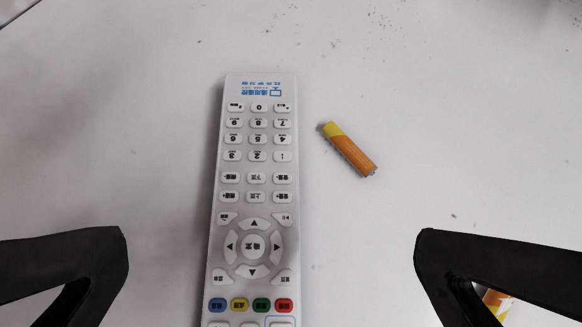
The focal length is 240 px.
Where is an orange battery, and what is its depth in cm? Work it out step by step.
Pixel: (368, 168)
Edge pixels: (325, 124), (372, 174)
Size in the image = sqrt((372 - 325)^2 + (174 - 124)^2) = 69 px
True size: about 4.4 cm
Depth = focal length * true size / size in the image = 240 * 4.4 / 69 = 15.3 cm
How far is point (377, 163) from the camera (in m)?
0.16
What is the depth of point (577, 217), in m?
0.15
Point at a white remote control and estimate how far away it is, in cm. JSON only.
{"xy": [267, 305], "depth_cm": 11.1}
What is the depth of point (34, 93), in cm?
17.3
